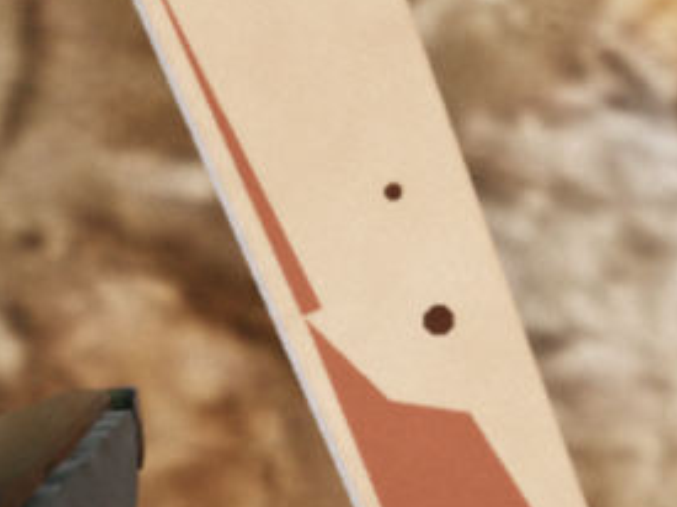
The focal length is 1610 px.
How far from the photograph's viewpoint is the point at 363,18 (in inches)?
4.72

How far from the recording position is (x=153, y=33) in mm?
125

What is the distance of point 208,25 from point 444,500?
0.039 meters

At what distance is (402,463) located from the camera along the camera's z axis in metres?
0.116

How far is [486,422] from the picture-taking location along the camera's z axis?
0.384 feet

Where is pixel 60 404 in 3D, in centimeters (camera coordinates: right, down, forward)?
(-1.7, 0.9, 9.9)

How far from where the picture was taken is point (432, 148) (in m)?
0.119

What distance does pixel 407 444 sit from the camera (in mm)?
116

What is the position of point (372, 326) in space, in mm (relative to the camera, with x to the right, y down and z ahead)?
(3, 5, 117)

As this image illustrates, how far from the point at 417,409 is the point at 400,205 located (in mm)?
15

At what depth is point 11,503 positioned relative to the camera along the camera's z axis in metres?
0.075

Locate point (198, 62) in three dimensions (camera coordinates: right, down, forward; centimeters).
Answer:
(-1.0, -1.4, 11.9)

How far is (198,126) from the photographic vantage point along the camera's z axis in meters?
0.122

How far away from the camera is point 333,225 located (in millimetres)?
118
